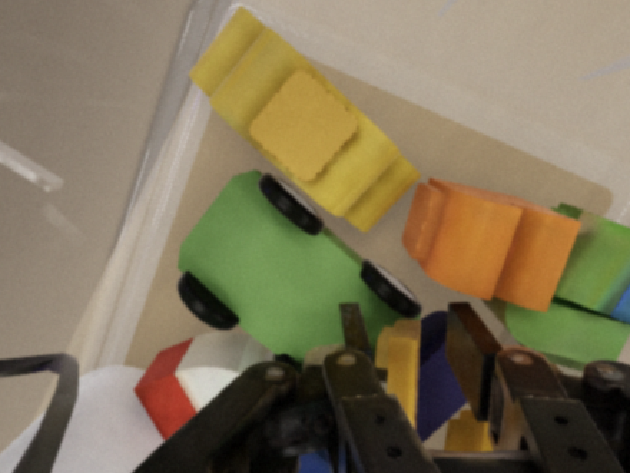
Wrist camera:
The distance from the fingertips to the spot at [629, 300] is 0.085 m.
In the gripper frame, the vertical correction needed to align with the spot at [603, 247] is 0.028 m up.
Seen from the wrist camera, the spot at [370, 310] is offset from the fingertips by 0.009 m left.
The spot at [603, 247] is positioned to the gripper's right.
The remaining forward travel before the fingers are even with the spot at [370, 310] is 0.017 m.
